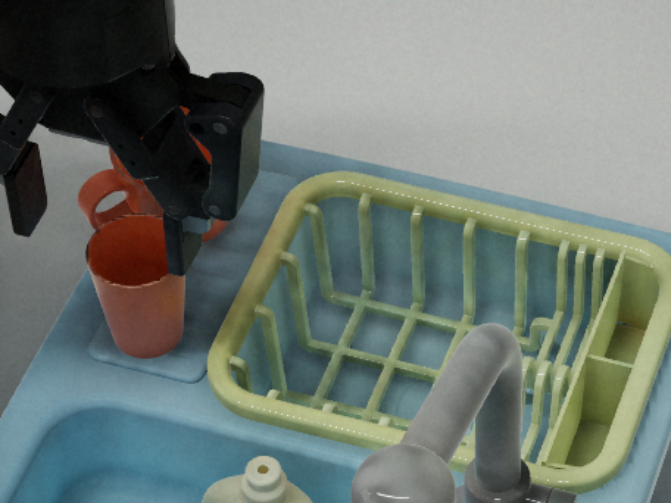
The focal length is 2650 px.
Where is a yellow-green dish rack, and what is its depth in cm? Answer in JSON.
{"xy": [587, 434], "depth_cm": 115.0}
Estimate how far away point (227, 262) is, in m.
1.16
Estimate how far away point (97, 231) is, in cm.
110.1
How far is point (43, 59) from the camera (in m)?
0.96
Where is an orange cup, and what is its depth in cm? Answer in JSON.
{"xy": [136, 247], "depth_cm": 112.0}
